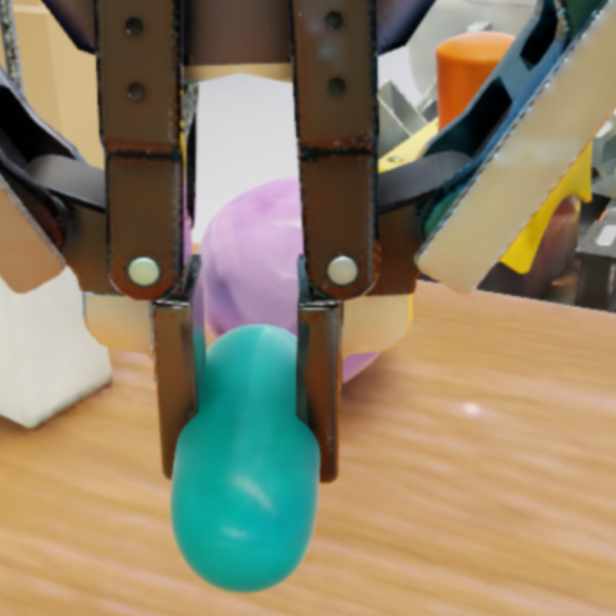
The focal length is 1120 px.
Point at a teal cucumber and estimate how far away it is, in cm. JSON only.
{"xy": [231, 541], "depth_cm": 17.4}
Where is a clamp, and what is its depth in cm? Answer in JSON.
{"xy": [604, 280], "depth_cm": 41.8}
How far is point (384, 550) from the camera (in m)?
0.273
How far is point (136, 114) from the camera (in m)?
0.161
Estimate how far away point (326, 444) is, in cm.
19.7
